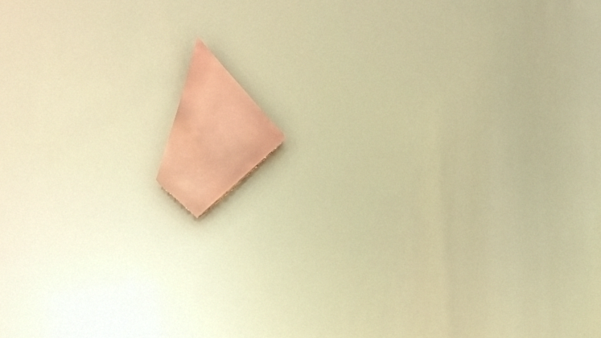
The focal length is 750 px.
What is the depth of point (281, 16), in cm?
15.5
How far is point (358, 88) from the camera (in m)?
0.152
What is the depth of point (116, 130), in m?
0.137
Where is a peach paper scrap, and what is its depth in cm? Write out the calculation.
Location: (209, 133)
Edges: (161, 160), (242, 88)
Size in pixels = √((242 - 161)² + (160 - 88)²) = 108 px
Actual size ≈ 2.1 cm
Distance from the camera = focal length · actual size / size in pixels = 750 · 2.1 / 108 = 14.6 cm
